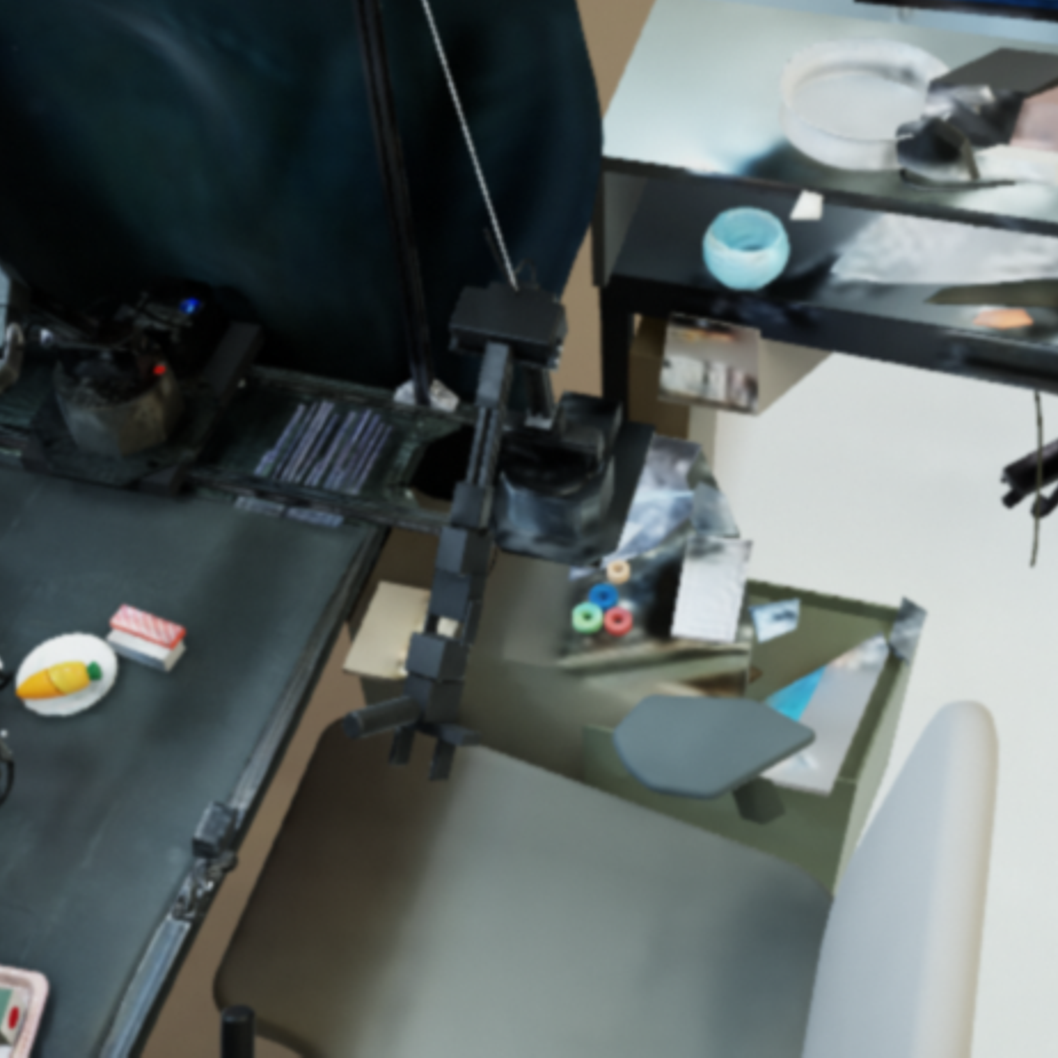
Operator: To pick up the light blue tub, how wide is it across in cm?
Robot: 11
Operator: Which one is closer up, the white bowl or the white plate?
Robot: white plate
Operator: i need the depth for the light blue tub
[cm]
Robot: 200
